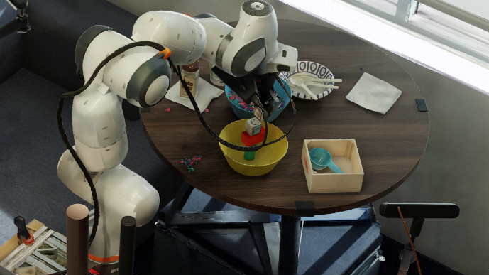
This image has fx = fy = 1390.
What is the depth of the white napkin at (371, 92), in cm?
397.1
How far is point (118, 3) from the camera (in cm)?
481.8
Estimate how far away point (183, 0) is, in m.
4.634
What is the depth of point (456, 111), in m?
4.262
